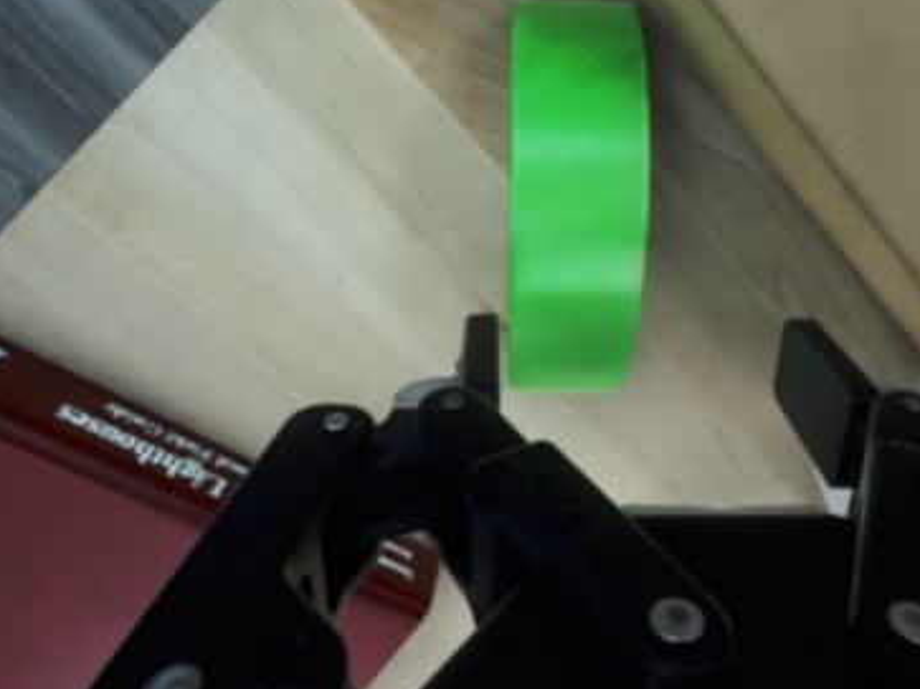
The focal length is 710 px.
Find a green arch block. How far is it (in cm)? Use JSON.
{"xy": [576, 183], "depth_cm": 20.2}
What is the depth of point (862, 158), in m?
0.183
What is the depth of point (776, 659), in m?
0.077
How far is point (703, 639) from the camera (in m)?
0.071
